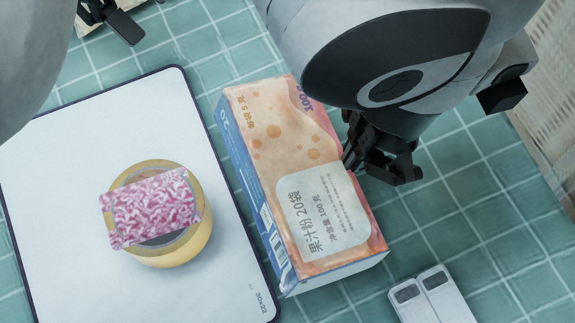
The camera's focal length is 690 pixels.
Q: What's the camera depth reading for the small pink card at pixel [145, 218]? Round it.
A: roughly 64cm
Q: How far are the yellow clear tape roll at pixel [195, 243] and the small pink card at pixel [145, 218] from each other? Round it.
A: roughly 5cm
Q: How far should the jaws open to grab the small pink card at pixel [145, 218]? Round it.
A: roughly 7cm
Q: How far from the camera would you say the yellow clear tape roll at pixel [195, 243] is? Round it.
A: roughly 65cm
